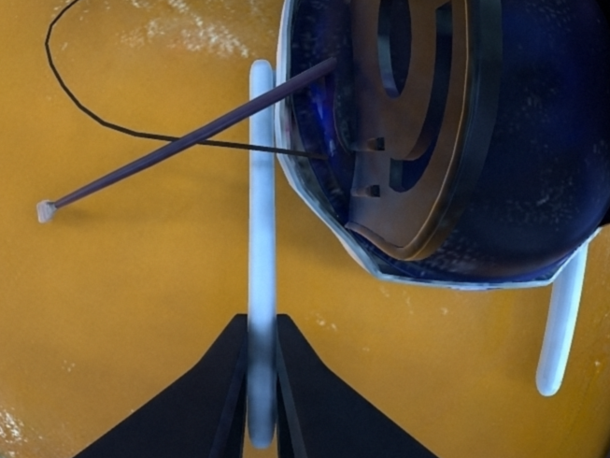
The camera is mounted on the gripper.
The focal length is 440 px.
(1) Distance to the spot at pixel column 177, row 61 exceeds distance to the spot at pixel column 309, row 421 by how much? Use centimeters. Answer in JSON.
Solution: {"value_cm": 11.5}
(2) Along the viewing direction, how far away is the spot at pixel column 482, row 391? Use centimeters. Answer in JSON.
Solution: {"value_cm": 19.2}
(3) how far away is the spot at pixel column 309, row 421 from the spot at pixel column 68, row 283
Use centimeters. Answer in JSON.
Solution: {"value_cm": 15.6}
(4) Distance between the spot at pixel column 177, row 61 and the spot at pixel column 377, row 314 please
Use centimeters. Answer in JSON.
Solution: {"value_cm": 13.9}
